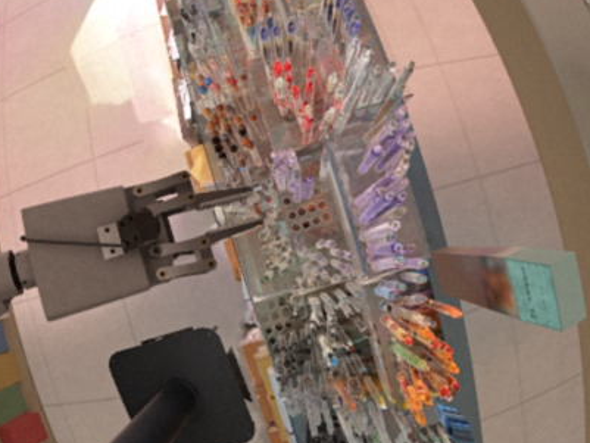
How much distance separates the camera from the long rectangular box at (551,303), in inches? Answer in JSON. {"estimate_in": 12.8}
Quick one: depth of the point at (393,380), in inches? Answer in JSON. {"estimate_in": 17.5}
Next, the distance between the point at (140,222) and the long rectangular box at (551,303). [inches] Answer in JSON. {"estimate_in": 15.0}
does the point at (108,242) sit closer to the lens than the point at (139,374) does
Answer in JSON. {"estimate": true}
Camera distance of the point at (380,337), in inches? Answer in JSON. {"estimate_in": 17.6}
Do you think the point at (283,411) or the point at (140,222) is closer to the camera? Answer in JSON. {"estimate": "point at (140,222)"}
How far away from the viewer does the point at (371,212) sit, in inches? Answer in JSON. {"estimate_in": 15.9}
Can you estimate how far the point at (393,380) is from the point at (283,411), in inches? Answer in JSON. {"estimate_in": 24.6}
